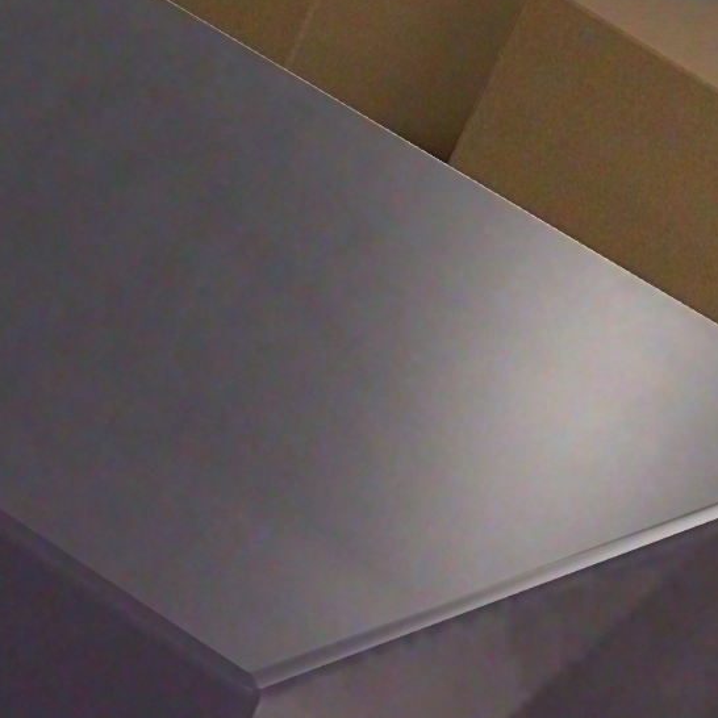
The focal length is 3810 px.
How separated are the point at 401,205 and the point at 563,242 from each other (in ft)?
0.17

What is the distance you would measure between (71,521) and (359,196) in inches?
10.46

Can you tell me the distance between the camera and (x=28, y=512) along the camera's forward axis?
0.65 m

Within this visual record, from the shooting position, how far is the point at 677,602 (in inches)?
31.67

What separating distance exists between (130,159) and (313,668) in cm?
23.9

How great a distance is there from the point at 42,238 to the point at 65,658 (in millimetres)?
163

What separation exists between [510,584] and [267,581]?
66 mm

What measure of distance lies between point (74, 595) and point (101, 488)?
41mm

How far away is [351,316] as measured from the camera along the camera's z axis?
816mm

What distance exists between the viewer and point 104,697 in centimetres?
63.0

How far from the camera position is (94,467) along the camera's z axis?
676mm

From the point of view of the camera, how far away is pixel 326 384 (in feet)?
2.52

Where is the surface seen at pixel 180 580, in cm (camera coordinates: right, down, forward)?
(-3.0, 3.8, 64.6)

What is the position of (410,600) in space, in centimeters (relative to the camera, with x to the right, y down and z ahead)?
(0.9, 4.3, 68.2)

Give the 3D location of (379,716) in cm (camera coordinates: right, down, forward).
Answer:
(0.4, 6.4, 67.7)

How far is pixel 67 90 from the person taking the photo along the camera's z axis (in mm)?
880

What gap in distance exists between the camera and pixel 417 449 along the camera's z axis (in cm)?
75.7

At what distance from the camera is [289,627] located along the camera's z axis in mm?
647
